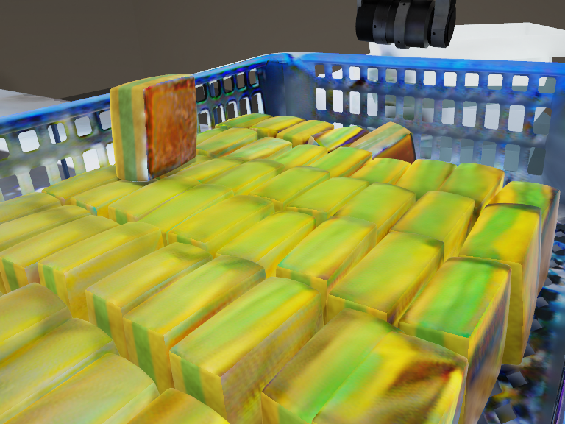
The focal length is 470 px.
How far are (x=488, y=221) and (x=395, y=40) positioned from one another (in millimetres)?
454

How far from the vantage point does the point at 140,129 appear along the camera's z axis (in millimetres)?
369

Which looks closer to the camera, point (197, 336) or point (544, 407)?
point (197, 336)

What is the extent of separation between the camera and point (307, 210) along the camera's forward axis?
334 mm

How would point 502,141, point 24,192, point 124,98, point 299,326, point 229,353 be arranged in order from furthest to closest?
point 502,141 > point 24,192 > point 124,98 > point 299,326 > point 229,353

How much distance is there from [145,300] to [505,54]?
140.5cm

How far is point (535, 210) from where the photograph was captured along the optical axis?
30.5 cm

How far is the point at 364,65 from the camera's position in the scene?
1.932ft

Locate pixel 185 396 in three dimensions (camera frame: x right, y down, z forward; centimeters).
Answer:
(-3.8, 7.3, 18.8)

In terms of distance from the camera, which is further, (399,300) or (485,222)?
(485,222)

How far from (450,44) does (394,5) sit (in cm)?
79.0

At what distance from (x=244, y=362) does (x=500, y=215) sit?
0.650ft

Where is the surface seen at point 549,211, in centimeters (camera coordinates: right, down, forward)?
(18.9, 0.0, 33.7)

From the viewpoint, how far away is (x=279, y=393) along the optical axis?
0.188 metres

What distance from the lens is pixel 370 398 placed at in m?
0.177

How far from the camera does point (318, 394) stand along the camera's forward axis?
0.609 feet

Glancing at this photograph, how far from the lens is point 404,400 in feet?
0.578
